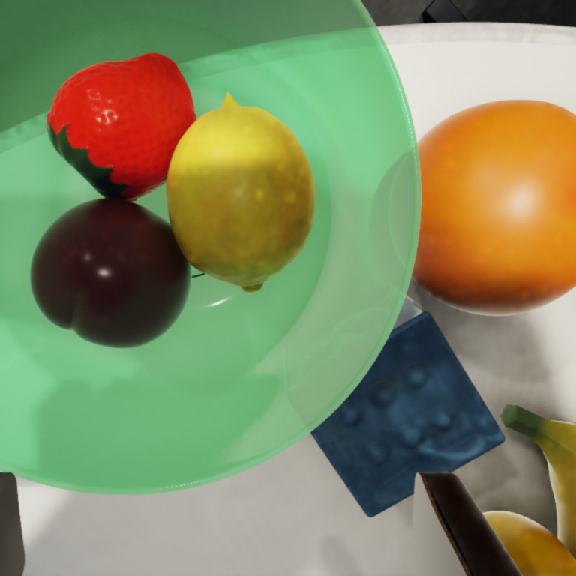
- Can you estimate how wide the toy lemon at (236, 214) actually is in cm?
- 5.1 cm.
- From this vantage point, how far off is the dark red plum at (136, 286) in cm?
- 14.7 cm.
- So how far away from us is the toy lemon at (236, 214) in this picture in cm?
- 14.2 cm.
